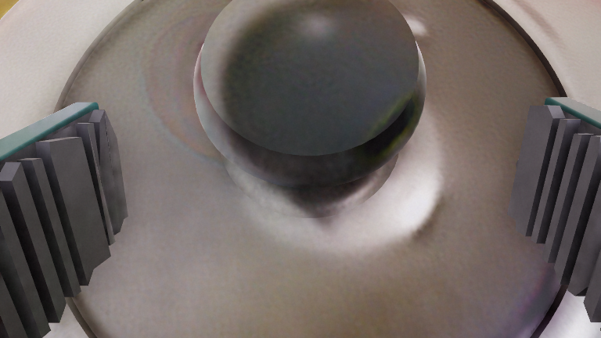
- distance from the point at (127,167) to the point at (394,259) (inches): 3.1
- the point at (154,64) range from camera (inches): 5.3
- depth to the point at (127,167) (inches): 4.8
- 3D dist the point at (154,64) to the point at (76,26) (inches): 1.4
